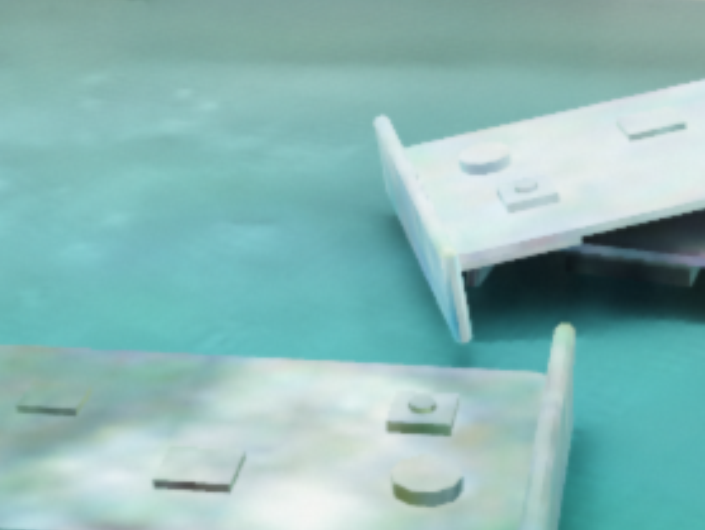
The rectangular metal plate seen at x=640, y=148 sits 22 centimeters from the camera.
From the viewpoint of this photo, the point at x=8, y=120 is 29 centimeters away.
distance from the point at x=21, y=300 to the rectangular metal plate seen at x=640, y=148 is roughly 8 centimeters
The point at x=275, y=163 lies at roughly 27 centimeters from the camera.
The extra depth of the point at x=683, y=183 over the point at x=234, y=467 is 4 centimeters.
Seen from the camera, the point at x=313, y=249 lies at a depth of 24 centimeters.
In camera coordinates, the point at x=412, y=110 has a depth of 28 centimeters.
